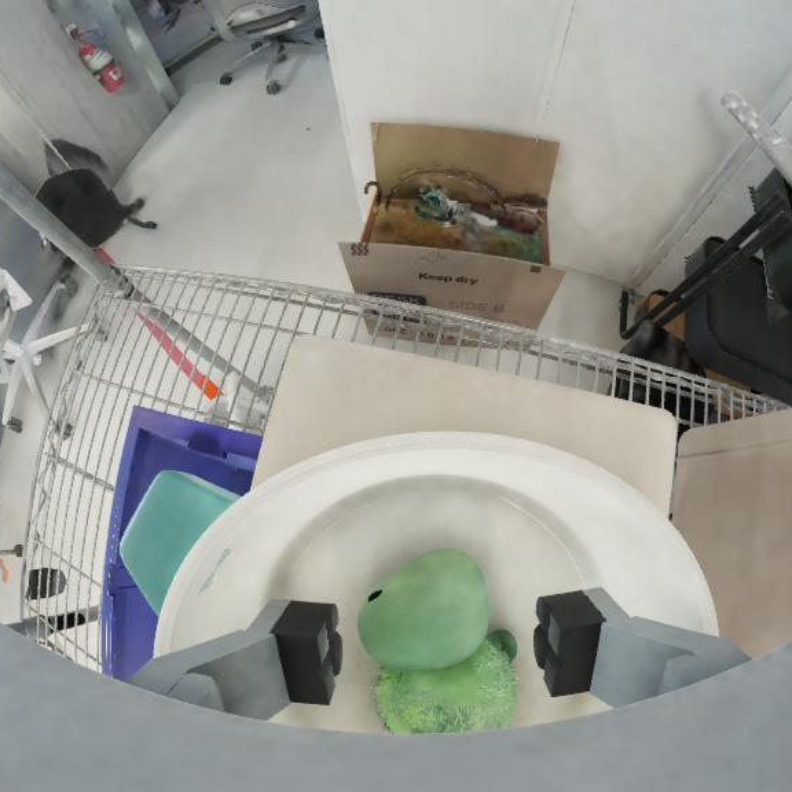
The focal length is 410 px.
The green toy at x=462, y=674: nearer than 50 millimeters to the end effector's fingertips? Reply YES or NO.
YES
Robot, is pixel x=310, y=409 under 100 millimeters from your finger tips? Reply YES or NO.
YES
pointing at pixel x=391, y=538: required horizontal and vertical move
left 14 millimeters, up 7 millimeters
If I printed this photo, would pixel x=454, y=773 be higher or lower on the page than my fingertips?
lower
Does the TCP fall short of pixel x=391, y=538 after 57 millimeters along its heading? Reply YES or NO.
NO
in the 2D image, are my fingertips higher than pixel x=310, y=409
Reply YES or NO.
NO
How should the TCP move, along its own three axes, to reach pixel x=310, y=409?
left 43 millimeters, up 47 millimeters, forward 55 millimeters
